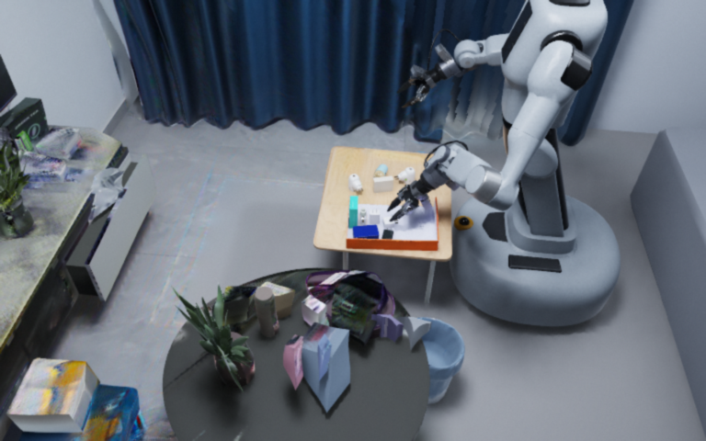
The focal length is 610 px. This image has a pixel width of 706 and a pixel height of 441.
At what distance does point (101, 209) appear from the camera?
211.5 cm

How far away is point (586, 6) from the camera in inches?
61.97

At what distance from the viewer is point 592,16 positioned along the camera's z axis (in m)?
1.55

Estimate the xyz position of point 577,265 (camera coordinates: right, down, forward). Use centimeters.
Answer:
(77.6, 15.7, 211.0)

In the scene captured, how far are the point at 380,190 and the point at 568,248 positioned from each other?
68.9cm

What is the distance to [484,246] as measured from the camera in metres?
2.17

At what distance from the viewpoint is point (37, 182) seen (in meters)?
2.14

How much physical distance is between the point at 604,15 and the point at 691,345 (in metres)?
1.17

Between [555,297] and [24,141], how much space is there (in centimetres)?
191.3

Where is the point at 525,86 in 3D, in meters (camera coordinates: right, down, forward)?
(0.482, -0.374, 1.707)

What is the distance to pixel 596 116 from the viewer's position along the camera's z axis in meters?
3.07

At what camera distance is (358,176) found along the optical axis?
2.29m

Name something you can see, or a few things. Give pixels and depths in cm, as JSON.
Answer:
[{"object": "plant", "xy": [212, 328], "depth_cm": 140.1}, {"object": "flask", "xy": [271, 323], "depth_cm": 165.6}, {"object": "clear bag", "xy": [111, 187], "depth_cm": 217.0}]

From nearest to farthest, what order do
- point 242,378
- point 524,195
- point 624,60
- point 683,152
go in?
1. point 242,378
2. point 524,195
3. point 683,152
4. point 624,60

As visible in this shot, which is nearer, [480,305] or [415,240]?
[415,240]

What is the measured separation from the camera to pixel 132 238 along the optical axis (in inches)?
89.43

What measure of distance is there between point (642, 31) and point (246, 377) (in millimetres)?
2320

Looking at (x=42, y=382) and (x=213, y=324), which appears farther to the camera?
(x=42, y=382)
